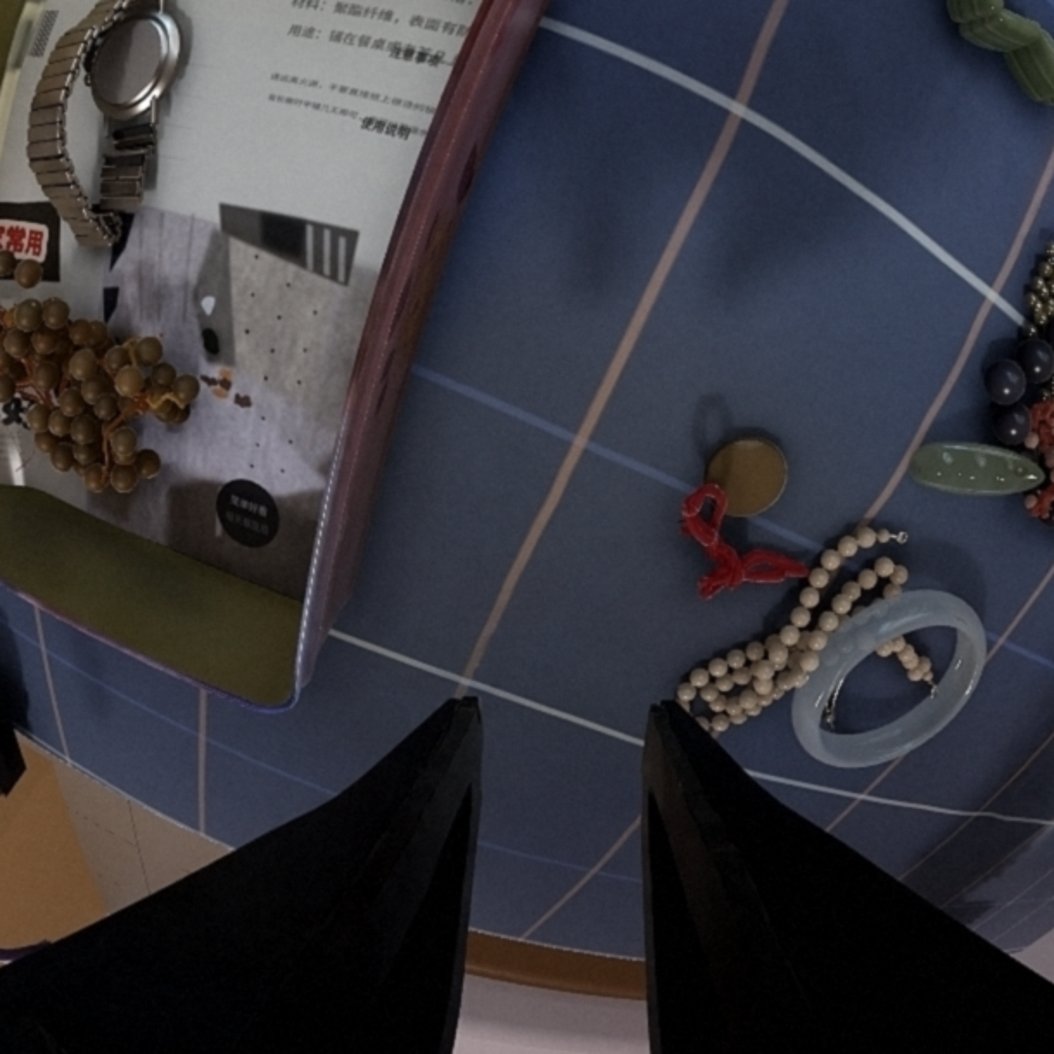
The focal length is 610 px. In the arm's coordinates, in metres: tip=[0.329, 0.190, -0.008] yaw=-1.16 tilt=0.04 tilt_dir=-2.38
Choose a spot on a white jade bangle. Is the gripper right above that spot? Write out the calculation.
White jade bangle: pixel (913, 614)
Spot straight below the gripper: (567, 503)
Offset right in the picture ≈ 0.105 m
Offset up in the picture ≈ -0.025 m
Picture right, in the arm's axes = (cos(yaw), sin(yaw)) = (cos(-1.16), sin(-1.16)) = (0.399, -0.917)
Picture up, in the arm's axes = (-sin(yaw), cos(yaw)) = (0.917, 0.399)
Move = offset right · picture right + offset up · picture up = 0.105 · (0.399, -0.917) + (-0.025) · (0.917, 0.399) = (0.019, -0.106) m
New position = tip + move = (0.329, 0.190) + (0.019, -0.106) = (0.348, 0.084) m
Length of the move = √(0.019² + (-0.106)²) = 0.108 m
Lined up (within 0.02 m)? 0.108 ≥ 0.02, so no
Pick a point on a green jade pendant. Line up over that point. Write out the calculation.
Green jade pendant: pixel (971, 472)
Spot straight below the gripper: (567, 503)
Offset right in the picture ≈ 0.115 m
Offset up in the picture ≈ 0.020 m
Picture right, in the arm's axes = (cos(yaw), sin(yaw)) = (cos(-1.16), sin(-1.16)) = (0.399, -0.917)
Picture up, in the arm's axes = (-sin(yaw), cos(yaw)) = (0.917, 0.399)
Move = offset right · picture right + offset up · picture up = 0.115 · (0.399, -0.917) + 0.020 · (0.917, 0.399) = (0.064, -0.097) m
New position = tip + move = (0.329, 0.190) + (0.064, -0.097) = (0.393, 0.093) m
Length of the move = √(0.064² + (-0.097)²) = 0.116 m
Already lined up (within 0.02 m)? 0.116 ≥ 0.02, so no
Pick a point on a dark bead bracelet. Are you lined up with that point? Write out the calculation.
Dark bead bracelet: pixel (1041, 356)
Spot straight below the gripper: (567, 503)
Offset right in the picture ≈ 0.133 m
Offset up in the picture ≈ 0.055 m
Picture right, in the arm's axes = (cos(yaw), sin(yaw)) = (cos(-1.16), sin(-1.16)) = (0.399, -0.917)
Picture up, in the arm's axes = (-sin(yaw), cos(yaw)) = (0.917, 0.399)
Move = offset right · picture right + offset up · picture up = 0.133 · (0.399, -0.917) + 0.055 · (0.917, 0.399) = (0.104, -0.100) m
New position = tip + move = (0.329, 0.190) + (0.104, -0.100) = (0.433, 0.090) m
Length of the move = √(0.104² + (-0.100)²) = 0.144 m
Lined up (within 0.02 m)? 0.144 ≥ 0.02, so no
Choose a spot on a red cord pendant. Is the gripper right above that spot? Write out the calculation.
Red cord pendant: pixel (752, 491)
Spot straight below the gripper: (567, 503)
Offset right in the picture ≈ 0.051 m
Offset up in the picture ≈ 0.006 m
Picture right, in the arm's axes = (cos(yaw), sin(yaw)) = (cos(-1.16), sin(-1.16)) = (0.399, -0.917)
Picture up, in the arm's axes = (-sin(yaw), cos(yaw)) = (0.917, 0.399)
Move = offset right · picture right + offset up · picture up = 0.051 · (0.399, -0.917) + 0.006 · (0.917, 0.399) = (0.026, -0.044) m
New position = tip + move = (0.329, 0.190) + (0.026, -0.044) = (0.355, 0.146) m
Length of the move = √(0.026² + (-0.044)²) = 0.051 m
Lined up (within 0.02 m)? 0.051 ≥ 0.02, so no
